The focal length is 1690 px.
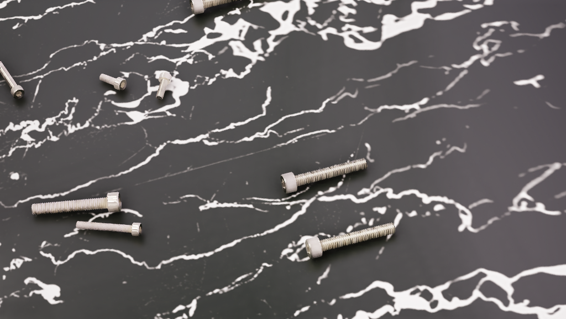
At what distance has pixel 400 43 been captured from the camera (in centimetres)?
95.4

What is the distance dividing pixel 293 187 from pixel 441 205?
0.077m

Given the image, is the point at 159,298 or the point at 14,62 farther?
the point at 14,62

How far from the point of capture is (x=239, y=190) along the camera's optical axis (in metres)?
0.884

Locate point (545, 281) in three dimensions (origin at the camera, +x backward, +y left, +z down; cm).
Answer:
(-83.3, -13.0, 6.0)

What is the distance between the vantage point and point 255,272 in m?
0.846

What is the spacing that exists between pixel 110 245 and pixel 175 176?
56mm

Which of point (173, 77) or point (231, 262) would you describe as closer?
point (231, 262)

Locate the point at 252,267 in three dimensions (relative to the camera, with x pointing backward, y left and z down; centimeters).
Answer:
(-84.8, 1.5, 5.4)

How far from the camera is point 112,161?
902 mm

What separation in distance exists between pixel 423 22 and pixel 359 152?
107mm

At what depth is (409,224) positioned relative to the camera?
0.862 metres

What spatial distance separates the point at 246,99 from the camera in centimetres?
93.0

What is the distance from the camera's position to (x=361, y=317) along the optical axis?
823 millimetres

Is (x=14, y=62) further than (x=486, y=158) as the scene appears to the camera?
Yes

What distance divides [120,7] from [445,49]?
0.629ft

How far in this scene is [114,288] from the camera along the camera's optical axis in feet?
2.766
